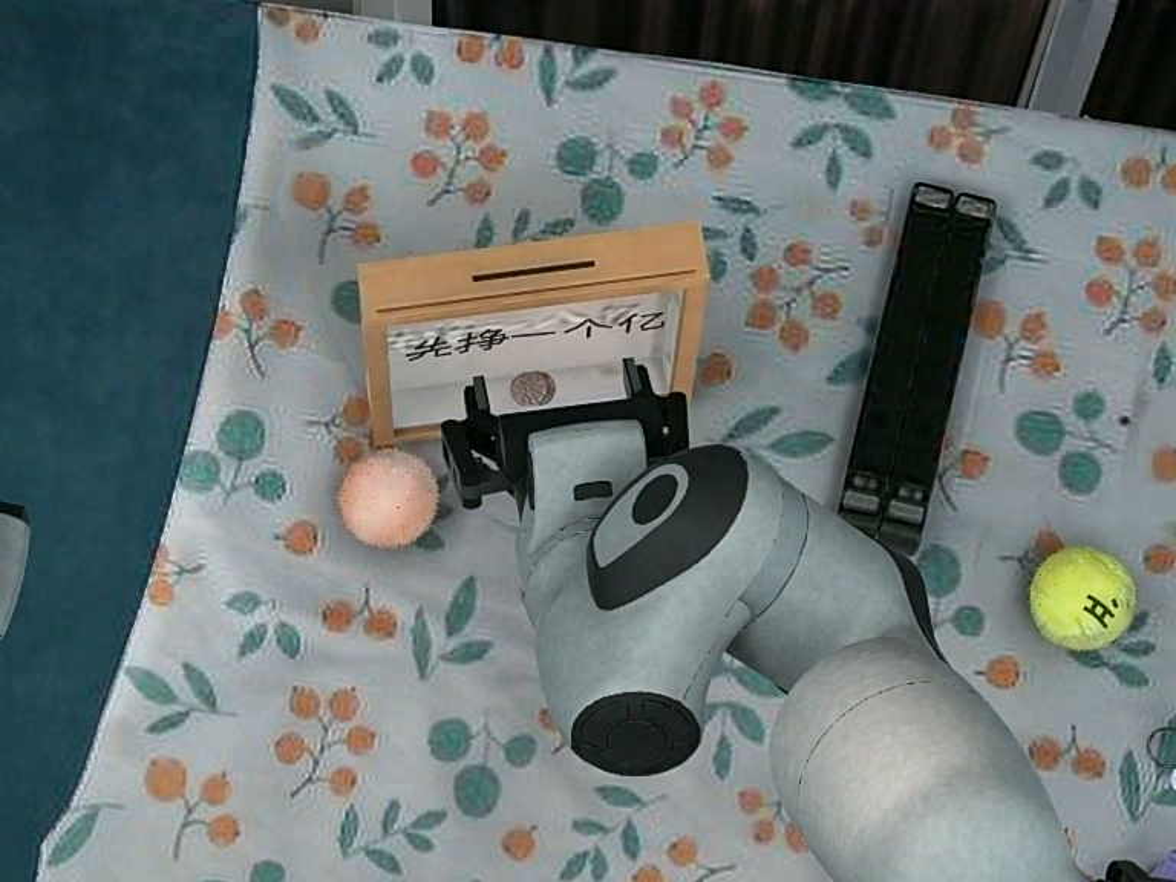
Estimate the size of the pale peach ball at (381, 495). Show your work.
Actual span ≈ 6.7 cm
Endpoints: (341, 482), (436, 514)
Span in pixels = √((436 - 341)² + (514 - 482)²) = 100 px
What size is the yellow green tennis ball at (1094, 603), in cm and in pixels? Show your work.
Actual span ≈ 6.9 cm
Endpoints: (1035, 573), (1129, 621)
Span in pixels = √((1129 - 1035)² + (621 - 573)²) = 106 px
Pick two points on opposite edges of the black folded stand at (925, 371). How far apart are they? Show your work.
Actual span ≈ 6.1 cm
Endpoints: (871, 359), (958, 379)
Span in pixels = √((958 - 871)² + (379 - 359)²) = 89 px
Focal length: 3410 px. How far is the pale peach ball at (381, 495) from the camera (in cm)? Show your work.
Depth = focal length · actual span / span in pixels = 3410 · 6.7 / 100 = 228.5 cm
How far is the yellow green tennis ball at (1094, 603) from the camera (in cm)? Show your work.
Depth = focal length · actual span / span in pixels = 3410 · 6.9 / 106 = 222.0 cm
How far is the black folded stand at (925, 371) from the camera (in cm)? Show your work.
Depth = focal length · actual span / span in pixels = 3410 · 6.1 / 89 = 233.7 cm
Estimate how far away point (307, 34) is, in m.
2.44
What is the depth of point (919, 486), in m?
2.30
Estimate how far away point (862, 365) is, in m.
2.36
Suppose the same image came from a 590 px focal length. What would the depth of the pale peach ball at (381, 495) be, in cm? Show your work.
Depth = focal length · actual span / span in pixels = 590 · 6.7 / 100 = 39.5 cm
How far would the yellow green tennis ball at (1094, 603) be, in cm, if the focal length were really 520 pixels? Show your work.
Depth = focal length · actual span / span in pixels = 520 · 6.9 / 106 = 33.8 cm
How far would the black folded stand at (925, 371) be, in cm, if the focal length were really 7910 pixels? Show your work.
Depth = focal length · actual span / span in pixels = 7910 · 6.1 / 89 = 542.1 cm
